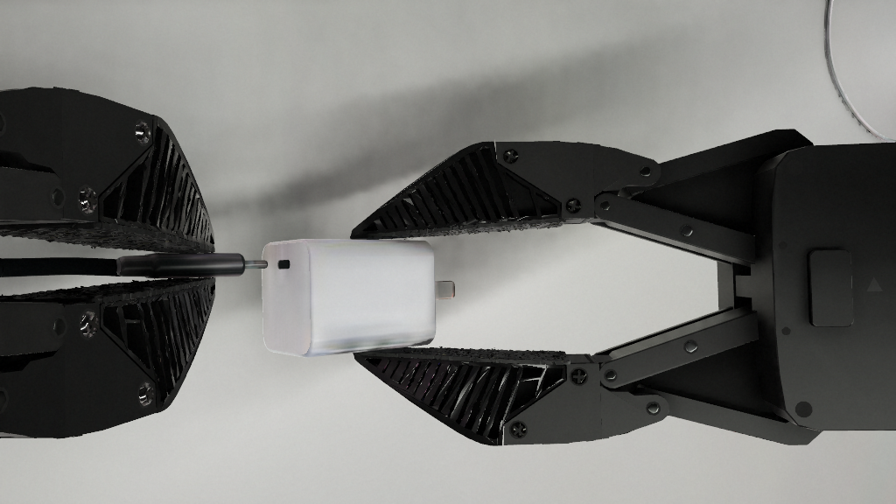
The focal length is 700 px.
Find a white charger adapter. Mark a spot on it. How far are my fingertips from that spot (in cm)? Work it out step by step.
Where the fingertips would meet: pixel (199, 265), depth: about 19.9 cm
White charger adapter: pixel (347, 305), depth: about 20.8 cm
Ahead = object depth - fingertip depth = 20.8 - 19.9 = 0.9 cm
Right of the fingertips: about 4.1 cm
Down from the fingertips: about 1.2 cm
Distance = sqrt(ahead^2 + right^2 + down^2) = sqrt(0.9^2 + 4.1^2 + 1.2^2) = 4.4 cm
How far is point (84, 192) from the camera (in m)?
0.125
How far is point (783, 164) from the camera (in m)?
0.195
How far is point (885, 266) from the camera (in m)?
0.191
